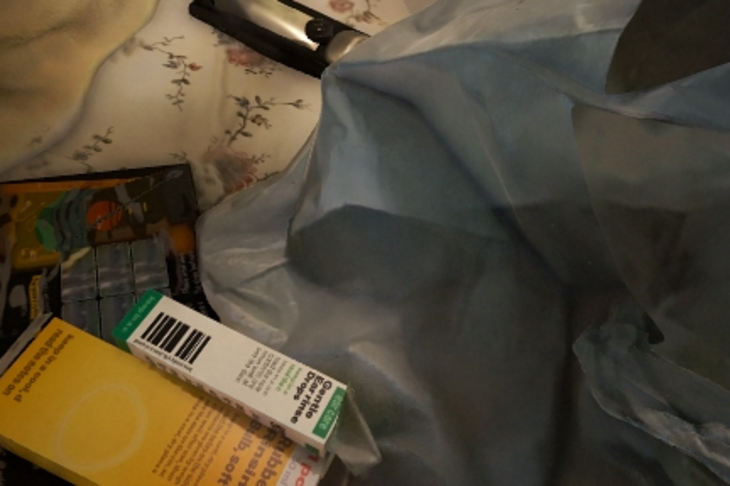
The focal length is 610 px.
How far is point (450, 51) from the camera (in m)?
0.23
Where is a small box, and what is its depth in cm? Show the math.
Pixel: (254, 382)
Edges: (137, 302), (381, 460)
Apparent size = sqrt((381 - 137)**2 + (460 - 302)**2) = 291 px
Real size ~ 12.0 cm
Depth = focal length * real size / apparent size = 610 * 12.0 / 291 = 25.2 cm
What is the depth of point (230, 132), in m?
0.41
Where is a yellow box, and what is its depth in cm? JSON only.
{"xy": [59, 382], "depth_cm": 23.9}
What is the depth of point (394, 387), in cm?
25.6
